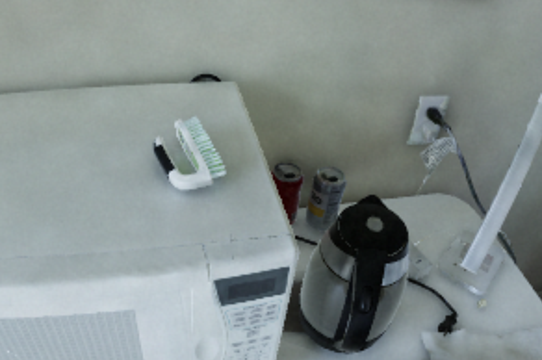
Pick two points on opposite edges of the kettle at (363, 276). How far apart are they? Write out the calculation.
Actual size ≈ 14.9 cm
Edges: (313, 252), (402, 296)
Size in pixels = √((402 - 313)² + (296 - 252)²) = 99 px
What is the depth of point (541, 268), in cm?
162.5
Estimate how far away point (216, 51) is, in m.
0.769
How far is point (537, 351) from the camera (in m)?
0.787
